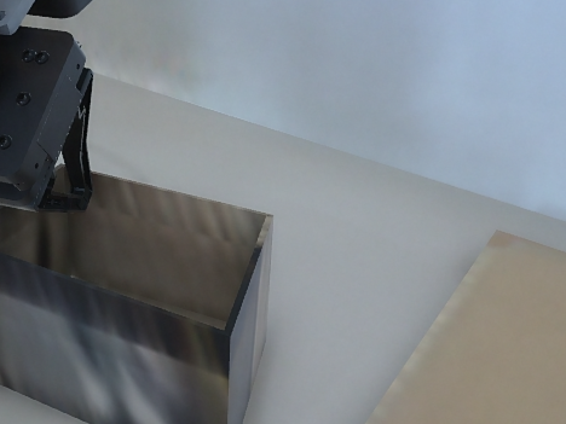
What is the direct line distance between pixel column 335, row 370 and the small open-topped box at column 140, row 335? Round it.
As the crow flies, pixel column 335, row 370 to the small open-topped box at column 140, row 335 is 0.12 m.
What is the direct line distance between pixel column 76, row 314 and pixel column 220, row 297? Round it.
As the crow flies, pixel column 76, row 314 to pixel column 220, row 297 is 0.10 m.
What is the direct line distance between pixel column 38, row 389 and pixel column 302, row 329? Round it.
As the crow flies, pixel column 38, row 389 to pixel column 302, row 329 is 0.14 m.
